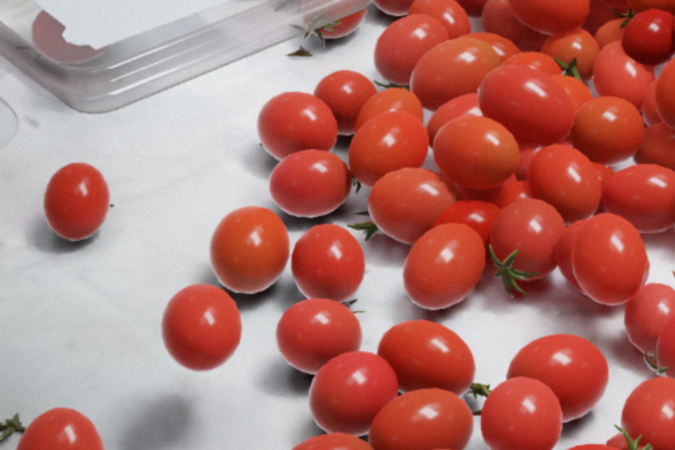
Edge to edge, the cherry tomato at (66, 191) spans 0.025 meters.
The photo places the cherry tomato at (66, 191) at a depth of 0.680 meters.
